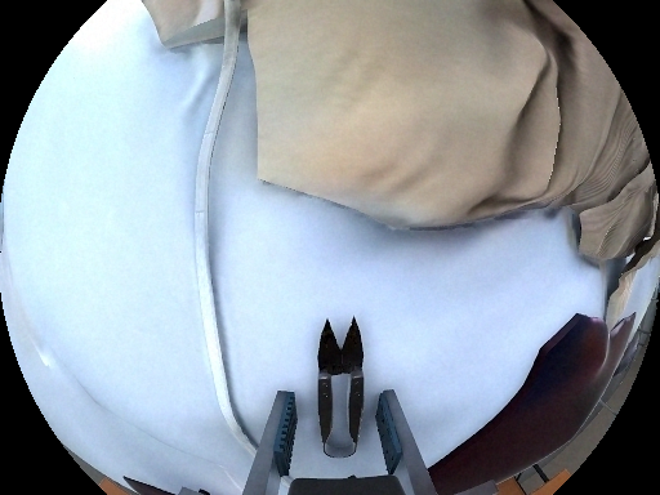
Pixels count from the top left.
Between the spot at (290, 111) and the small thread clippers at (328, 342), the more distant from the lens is the small thread clippers at (328, 342).
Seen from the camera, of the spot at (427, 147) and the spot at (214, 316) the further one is the spot at (214, 316).
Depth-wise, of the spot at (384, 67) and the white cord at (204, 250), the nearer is the spot at (384, 67).
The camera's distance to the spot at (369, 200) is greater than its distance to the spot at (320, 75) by 0.9in.
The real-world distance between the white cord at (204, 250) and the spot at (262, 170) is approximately 1.7in.
